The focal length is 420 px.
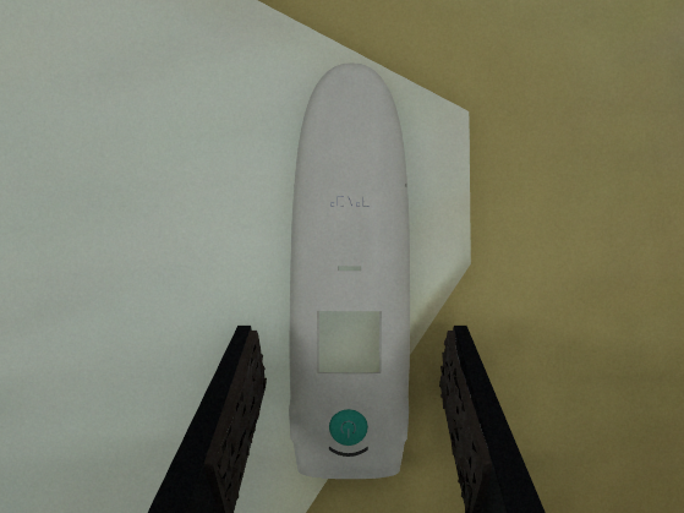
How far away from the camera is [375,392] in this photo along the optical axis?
13.1 cm

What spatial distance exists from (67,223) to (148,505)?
0.099 m

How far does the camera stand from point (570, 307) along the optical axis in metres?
0.141

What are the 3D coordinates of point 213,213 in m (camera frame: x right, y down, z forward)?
(-0.043, -0.014, 0.144)

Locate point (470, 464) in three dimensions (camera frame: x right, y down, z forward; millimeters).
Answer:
(31, 50, 99)

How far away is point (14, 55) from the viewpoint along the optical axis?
14.7 centimetres

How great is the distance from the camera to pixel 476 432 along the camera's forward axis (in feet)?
0.317

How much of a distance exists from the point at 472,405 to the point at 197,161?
114 millimetres

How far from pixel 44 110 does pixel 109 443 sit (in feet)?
0.374

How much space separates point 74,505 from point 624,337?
0.196 metres

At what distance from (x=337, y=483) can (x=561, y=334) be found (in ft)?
0.304

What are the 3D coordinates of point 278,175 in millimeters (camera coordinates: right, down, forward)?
(-21, -27, 143)

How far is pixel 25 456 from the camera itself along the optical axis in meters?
0.147

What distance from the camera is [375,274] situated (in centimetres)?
13.1

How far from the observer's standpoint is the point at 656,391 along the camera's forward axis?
0.139 m

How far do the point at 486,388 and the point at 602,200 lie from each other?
0.268 ft

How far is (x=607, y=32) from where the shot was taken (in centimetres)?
14.1

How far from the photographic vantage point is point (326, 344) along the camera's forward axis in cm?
14.2
